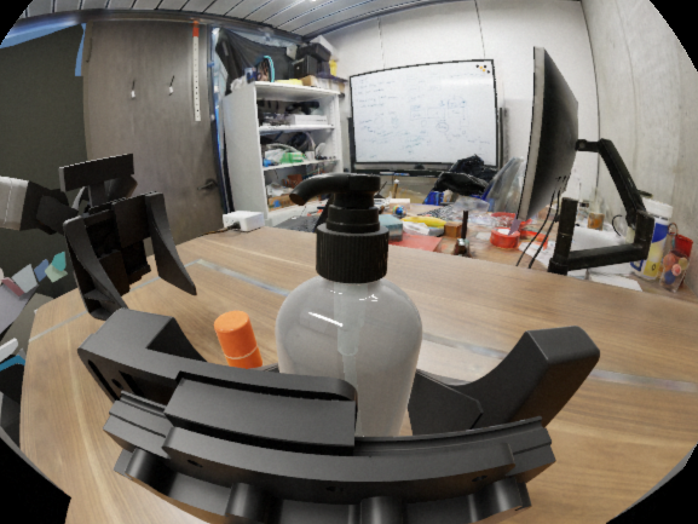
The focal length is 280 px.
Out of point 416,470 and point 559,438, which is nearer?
point 416,470

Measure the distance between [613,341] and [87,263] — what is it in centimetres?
58.7

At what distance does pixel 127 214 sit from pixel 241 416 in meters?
0.30

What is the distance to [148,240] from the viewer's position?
1.57 meters

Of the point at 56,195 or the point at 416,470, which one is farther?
the point at 56,195

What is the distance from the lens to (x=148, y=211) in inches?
9.66

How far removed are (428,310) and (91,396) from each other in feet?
1.50

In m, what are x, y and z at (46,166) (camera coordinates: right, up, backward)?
(-1.754, 0.549, -0.835)

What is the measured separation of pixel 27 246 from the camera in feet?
2.65

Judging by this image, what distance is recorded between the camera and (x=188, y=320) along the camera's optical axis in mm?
365

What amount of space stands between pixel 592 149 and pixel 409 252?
2.035ft

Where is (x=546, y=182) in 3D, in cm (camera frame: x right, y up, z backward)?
(43.5, 17.3, -48.5)

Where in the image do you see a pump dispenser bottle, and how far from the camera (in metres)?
[350, 306], 0.104 metres

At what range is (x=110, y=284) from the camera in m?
0.18

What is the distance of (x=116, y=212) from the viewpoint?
0.21m

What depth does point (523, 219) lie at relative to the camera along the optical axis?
517 mm

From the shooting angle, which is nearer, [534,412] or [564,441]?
[534,412]

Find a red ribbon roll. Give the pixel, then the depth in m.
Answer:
(506, 241), 0.710 m

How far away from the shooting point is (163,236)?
0.25 m
